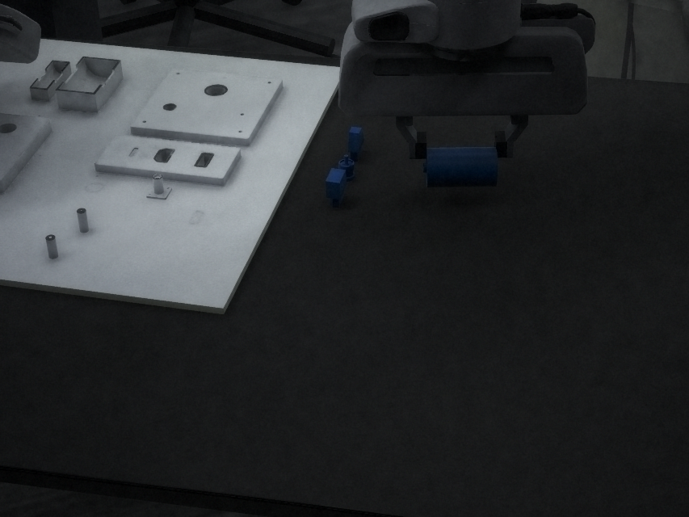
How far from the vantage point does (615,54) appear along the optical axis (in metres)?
2.139

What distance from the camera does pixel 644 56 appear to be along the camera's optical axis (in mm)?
2117

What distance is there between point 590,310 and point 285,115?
378mm

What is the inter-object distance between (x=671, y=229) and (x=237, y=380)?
385 mm

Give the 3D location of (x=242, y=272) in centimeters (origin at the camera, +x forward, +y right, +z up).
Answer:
(116.0, -8.0, -1.1)

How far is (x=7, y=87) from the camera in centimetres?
140.9

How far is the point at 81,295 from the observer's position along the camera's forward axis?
1148 mm

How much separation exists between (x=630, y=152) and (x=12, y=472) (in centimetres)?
60.4

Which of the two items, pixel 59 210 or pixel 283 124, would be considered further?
pixel 283 124

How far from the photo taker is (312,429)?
1017mm

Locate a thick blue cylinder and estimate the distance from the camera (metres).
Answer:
(455, 161), 1.211 metres

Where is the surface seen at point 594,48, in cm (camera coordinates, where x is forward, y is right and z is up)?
(215.1, 36.4, 30.5)

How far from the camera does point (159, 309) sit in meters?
1.131

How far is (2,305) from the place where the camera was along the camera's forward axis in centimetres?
114.2

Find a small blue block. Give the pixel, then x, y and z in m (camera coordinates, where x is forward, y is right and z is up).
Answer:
(355, 135), at (1.284, 0.010, 0.107)

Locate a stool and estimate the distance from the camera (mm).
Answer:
(241, 20), 2920 mm

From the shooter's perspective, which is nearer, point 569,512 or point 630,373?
point 569,512

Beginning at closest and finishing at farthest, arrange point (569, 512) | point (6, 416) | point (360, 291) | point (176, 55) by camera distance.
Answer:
point (569, 512)
point (6, 416)
point (360, 291)
point (176, 55)

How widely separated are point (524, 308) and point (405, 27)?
233mm

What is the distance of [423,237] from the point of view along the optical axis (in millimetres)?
1198
